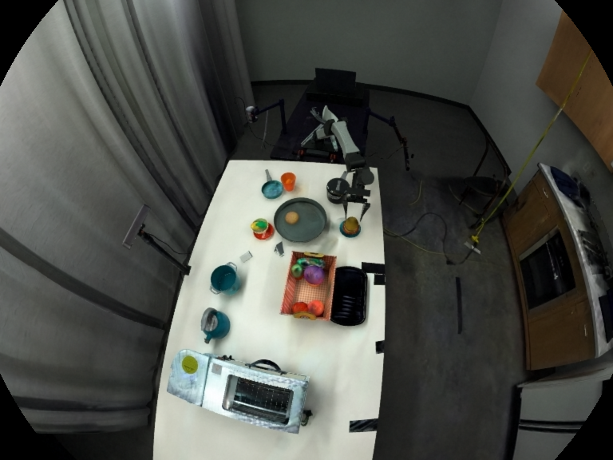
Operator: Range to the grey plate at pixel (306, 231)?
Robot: 1079 millimetres
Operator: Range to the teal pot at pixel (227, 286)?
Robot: 956 millimetres
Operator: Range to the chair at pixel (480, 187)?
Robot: 1620 millimetres
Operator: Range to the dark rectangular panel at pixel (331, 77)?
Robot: 1583 millimetres
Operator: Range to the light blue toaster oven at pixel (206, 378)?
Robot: 585 millimetres
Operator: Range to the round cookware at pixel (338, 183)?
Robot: 1107 millimetres
